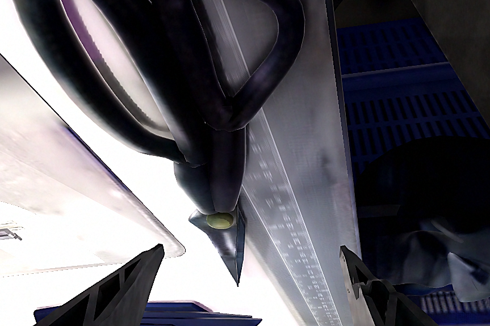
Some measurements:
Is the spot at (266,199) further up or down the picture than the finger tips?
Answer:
up
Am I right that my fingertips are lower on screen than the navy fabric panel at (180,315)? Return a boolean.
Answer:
false
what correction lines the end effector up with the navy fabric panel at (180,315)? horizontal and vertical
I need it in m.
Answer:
left 0.082 m and down 0.197 m
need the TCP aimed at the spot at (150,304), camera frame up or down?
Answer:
down
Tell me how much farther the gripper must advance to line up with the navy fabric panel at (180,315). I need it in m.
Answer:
~0.120 m
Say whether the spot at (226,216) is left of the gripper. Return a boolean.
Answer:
true
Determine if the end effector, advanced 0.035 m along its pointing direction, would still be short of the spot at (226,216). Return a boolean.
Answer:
true
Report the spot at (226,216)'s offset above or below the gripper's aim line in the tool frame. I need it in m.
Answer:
down 0.033 m
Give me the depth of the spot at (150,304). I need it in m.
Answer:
~0.304 m
